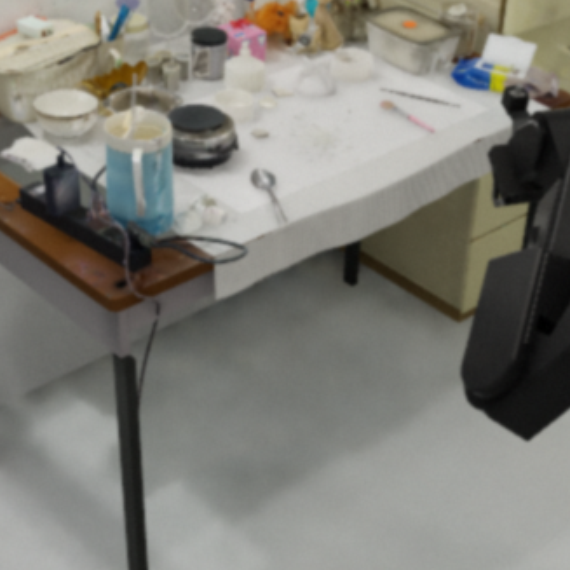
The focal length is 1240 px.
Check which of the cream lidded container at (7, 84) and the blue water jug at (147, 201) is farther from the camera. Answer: the cream lidded container
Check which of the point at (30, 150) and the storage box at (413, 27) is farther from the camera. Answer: the storage box at (413, 27)
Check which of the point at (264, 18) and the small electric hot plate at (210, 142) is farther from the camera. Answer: the point at (264, 18)
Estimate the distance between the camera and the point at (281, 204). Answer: about 6.7 ft
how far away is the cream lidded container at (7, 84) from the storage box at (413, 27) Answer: about 2.7 ft
